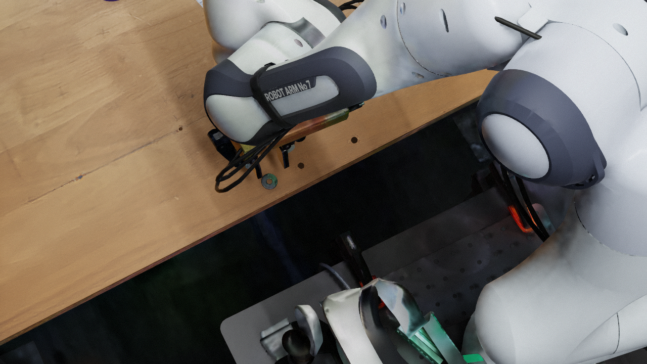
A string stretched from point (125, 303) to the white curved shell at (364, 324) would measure 1.11 m.
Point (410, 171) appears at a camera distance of 2.71 m.
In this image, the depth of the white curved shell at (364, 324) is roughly 1.56 m.
